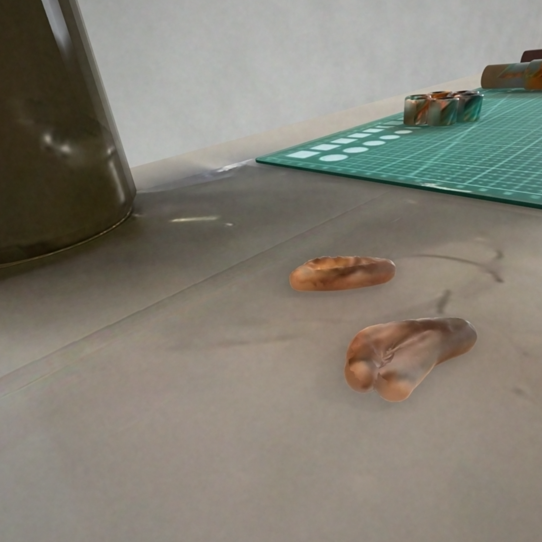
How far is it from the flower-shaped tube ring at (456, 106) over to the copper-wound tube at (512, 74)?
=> 8.0 inches.
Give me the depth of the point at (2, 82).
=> 5.1 inches.
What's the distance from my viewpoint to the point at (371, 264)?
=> 4.3 inches.
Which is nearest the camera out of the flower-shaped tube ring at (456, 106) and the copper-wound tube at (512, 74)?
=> The flower-shaped tube ring.
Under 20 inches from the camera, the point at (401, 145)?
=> Yep.
